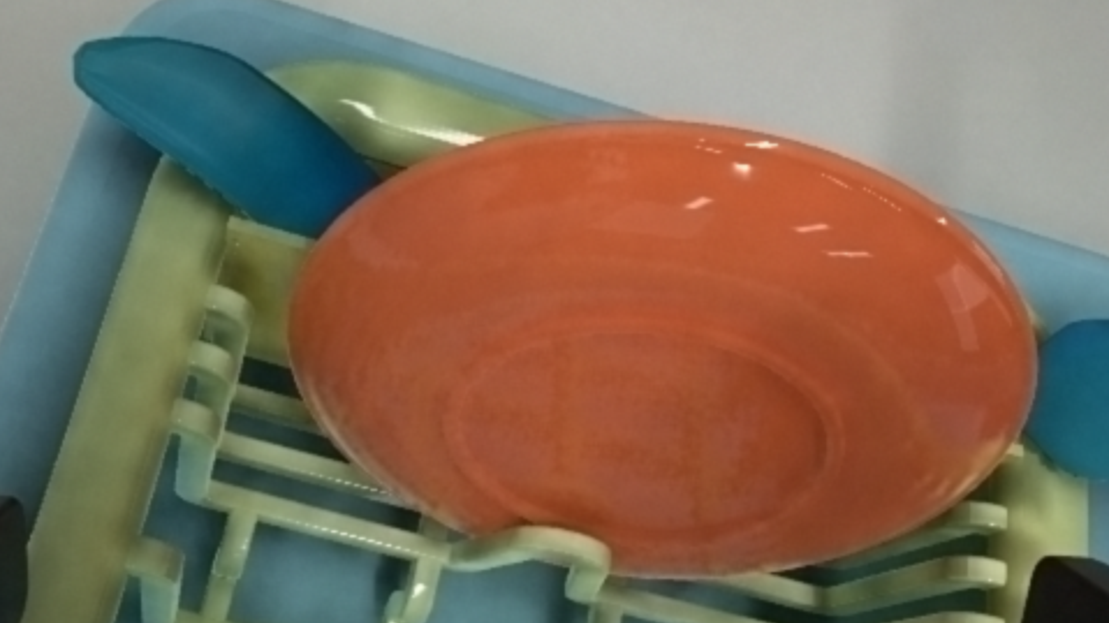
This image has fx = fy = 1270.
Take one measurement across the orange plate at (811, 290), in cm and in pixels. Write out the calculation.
Physical span ~ 9.5 cm
Edge pixels: (287, 349), (1037, 349)
Span in the image = 1037 - 287 = 750 px
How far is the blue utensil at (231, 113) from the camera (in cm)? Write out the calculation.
Physical span ~ 1.6 cm
Edge pixels: (189, 171), (261, 73)
Span in the image = sqrt((261 - 189)**2 + (171 - 73)**2) = 122 px
Depth = focal length * physical span / span in the image = 1270 * 1.6 / 122 = 16.7 cm
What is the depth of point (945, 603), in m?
0.204
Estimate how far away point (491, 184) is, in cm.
14.3
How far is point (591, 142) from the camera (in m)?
0.138
